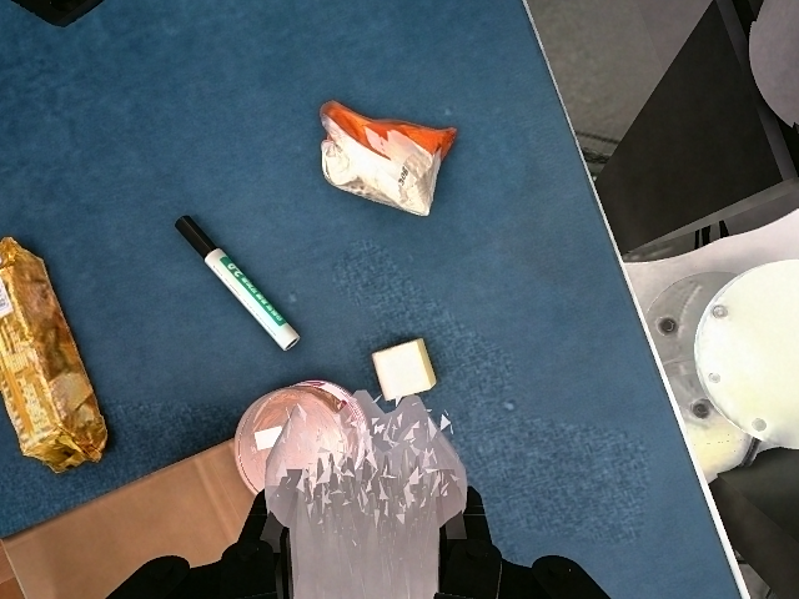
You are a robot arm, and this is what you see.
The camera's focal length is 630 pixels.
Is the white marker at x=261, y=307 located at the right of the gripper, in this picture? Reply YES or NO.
NO
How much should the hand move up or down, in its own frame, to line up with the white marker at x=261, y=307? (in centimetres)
Move 2.1cm down.
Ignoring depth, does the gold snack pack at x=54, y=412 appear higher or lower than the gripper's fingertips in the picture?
In the picture, the gold snack pack at x=54, y=412 appears higher than the gripper's fingertips.
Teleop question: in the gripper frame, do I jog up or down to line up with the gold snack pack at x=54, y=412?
Move down.
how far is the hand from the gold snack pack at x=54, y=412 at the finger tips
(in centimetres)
It's 39.8cm.
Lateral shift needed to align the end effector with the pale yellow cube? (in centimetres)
Roughly 1.7cm right.
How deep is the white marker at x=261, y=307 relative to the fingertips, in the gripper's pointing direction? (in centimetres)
30.2cm in the pointing direction.
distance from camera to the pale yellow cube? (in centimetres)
It's roughly 44.8cm from the lens.
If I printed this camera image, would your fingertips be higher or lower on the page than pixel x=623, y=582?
In the camera image, the fingertips appear higher than pixel x=623, y=582.
